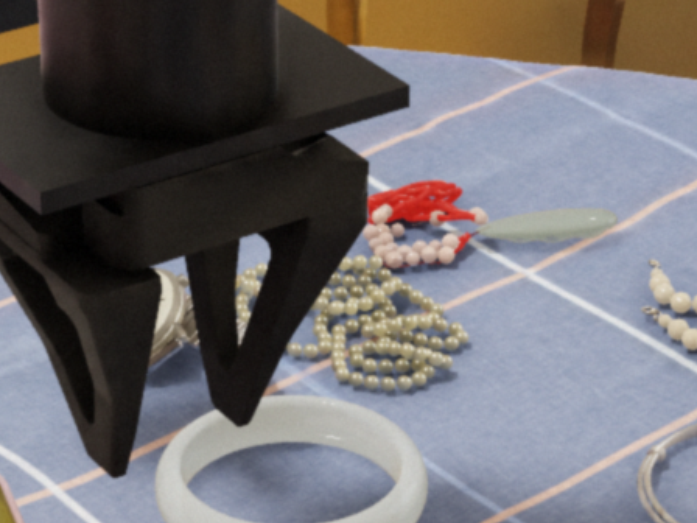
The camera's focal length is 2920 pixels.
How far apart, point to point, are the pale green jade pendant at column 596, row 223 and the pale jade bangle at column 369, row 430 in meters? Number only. 0.145
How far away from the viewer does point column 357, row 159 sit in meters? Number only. 0.711
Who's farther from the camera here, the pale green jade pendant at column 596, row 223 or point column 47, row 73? pale green jade pendant at column 596, row 223
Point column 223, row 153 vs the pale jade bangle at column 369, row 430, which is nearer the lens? point column 223, row 153
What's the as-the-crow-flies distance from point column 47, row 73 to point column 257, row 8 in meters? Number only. 0.053
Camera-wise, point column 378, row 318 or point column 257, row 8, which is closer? point column 257, row 8
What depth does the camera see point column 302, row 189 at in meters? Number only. 0.705
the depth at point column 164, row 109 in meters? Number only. 0.677
